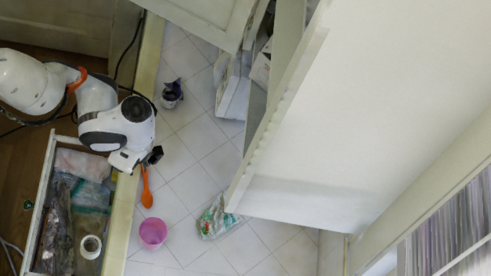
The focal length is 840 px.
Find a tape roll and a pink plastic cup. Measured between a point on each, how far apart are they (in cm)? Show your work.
Tape roll: at (92, 255), depth: about 235.2 cm
Pink plastic cup: at (154, 234), depth: about 224.8 cm
Difference in the image plane: about 19.3 cm
Depth difference = 235.2 - 224.8 = 10.4 cm
Distance = sqrt(difference in the image plane^2 + depth difference^2) = sqrt(19.3^2 + 10.4^2) = 21.9 cm
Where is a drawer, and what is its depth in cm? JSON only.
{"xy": [33, 237], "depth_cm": 231.5}
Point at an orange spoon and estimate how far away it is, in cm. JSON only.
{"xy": [147, 199], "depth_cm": 228.9}
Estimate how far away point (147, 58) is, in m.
2.483
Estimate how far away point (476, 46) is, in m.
1.238
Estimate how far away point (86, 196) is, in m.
2.472
